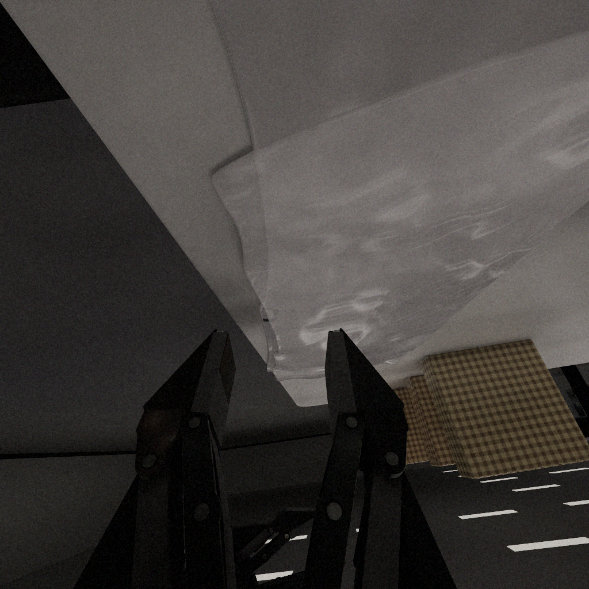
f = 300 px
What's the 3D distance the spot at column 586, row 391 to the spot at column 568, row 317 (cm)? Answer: Approximately 98.4 cm.
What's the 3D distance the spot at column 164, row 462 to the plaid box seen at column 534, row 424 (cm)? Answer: Approximately 29.7 cm.
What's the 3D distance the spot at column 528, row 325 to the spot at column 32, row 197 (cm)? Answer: Approximately 134.7 cm.
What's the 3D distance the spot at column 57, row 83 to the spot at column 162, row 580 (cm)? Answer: Approximately 75.2 cm.
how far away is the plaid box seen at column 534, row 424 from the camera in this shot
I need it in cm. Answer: Approximately 25.0 cm.
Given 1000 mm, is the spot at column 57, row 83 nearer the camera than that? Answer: Yes.
